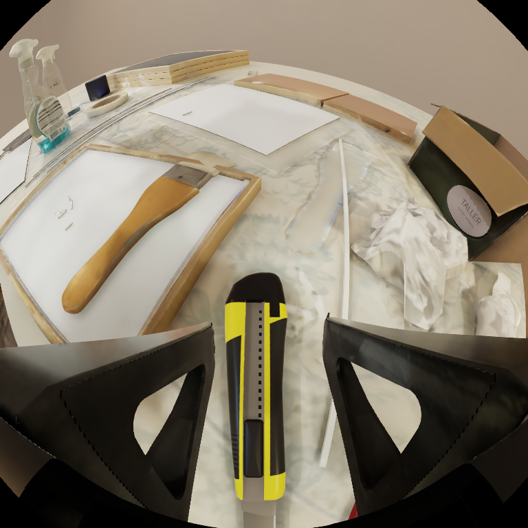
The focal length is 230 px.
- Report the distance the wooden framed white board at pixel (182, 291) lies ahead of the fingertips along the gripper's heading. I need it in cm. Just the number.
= 6.1
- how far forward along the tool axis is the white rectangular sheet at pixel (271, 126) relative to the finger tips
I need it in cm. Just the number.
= 24.8
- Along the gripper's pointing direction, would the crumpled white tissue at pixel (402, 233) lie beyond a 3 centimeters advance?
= Yep
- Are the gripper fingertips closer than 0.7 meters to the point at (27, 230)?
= Yep
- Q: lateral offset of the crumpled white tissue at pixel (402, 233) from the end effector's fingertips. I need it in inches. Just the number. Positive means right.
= 3.5
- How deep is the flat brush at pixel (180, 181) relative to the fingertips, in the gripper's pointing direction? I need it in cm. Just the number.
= 13.2
